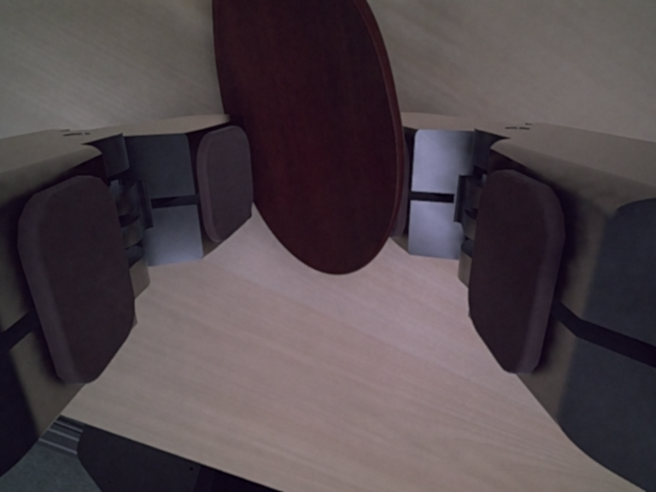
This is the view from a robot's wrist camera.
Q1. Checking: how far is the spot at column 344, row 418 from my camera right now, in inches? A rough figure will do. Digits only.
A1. 8

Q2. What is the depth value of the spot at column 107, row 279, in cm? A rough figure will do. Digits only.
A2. 7

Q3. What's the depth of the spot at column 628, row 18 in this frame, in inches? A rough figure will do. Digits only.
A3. 6

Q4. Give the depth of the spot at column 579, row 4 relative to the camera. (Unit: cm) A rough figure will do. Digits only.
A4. 14

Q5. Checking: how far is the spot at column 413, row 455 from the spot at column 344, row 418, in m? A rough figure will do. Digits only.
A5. 0.04

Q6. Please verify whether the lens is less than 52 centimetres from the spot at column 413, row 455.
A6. Yes.

